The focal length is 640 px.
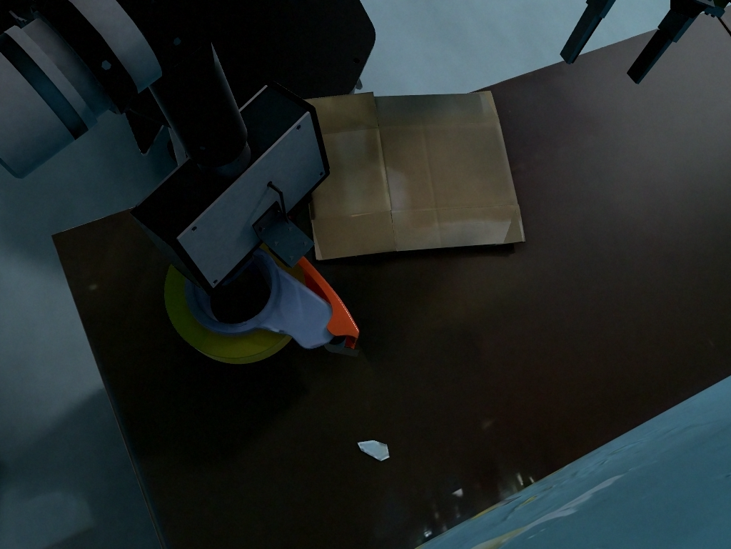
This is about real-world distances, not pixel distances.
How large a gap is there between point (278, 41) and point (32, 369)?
830mm

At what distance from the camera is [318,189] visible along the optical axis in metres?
0.687

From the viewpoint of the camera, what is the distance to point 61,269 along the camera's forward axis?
1.386m

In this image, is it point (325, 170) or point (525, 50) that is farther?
point (525, 50)

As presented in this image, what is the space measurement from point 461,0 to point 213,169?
1.584 m

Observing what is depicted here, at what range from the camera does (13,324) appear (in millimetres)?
1333

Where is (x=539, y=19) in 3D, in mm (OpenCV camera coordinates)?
(492, -720, 1816)

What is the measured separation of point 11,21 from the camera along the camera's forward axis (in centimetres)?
36.9

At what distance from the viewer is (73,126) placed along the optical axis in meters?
0.307

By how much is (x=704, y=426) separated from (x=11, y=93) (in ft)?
1.669

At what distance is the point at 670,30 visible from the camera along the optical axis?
580 millimetres

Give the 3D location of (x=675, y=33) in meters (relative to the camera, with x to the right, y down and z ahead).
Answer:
(0.278, -0.215, 0.574)

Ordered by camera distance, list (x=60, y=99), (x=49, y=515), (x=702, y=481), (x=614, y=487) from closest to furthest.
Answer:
(x=60, y=99), (x=702, y=481), (x=614, y=487), (x=49, y=515)

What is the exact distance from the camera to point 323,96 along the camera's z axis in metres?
1.249

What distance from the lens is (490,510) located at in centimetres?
59.0

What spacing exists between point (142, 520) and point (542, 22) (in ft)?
5.296

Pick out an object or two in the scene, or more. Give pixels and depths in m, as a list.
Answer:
- brown cardboard box (377, 152): 0.701 m

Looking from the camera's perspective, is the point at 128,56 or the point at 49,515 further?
the point at 49,515
